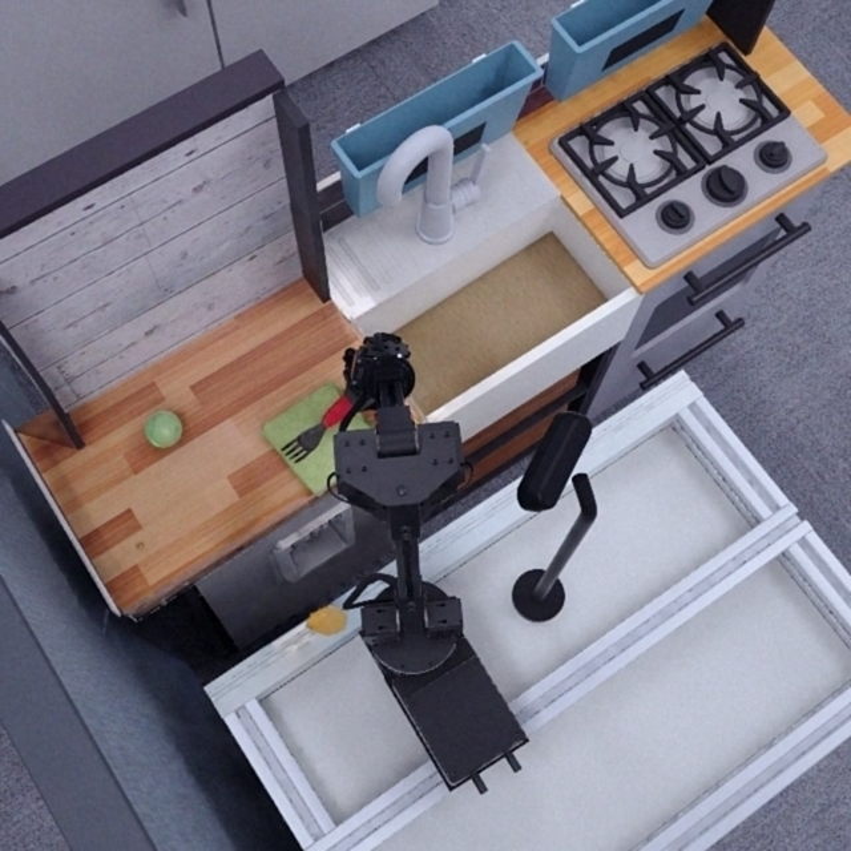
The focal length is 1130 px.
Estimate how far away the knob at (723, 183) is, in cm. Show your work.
Real size: about 4.7 cm
Opposite edges: (706, 183), (744, 183)
Size in pixels = 744 - 706 = 38 px
Distance from the camera = focal length * real size / size in pixels = 1130 * 4.7 / 38 = 139.8 cm
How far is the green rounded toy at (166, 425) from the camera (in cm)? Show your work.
Real size: about 4.1 cm
Opposite edges: (150, 442), (176, 416)
Size in pixels = sqrt((176 - 150)^2 + (442 - 416)^2) = 37 px
Distance from the camera = focal length * real size / size in pixels = 1130 * 4.1 / 37 = 125.2 cm
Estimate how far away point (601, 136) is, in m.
1.410
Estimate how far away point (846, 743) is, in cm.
171.3
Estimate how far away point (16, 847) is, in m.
1.628
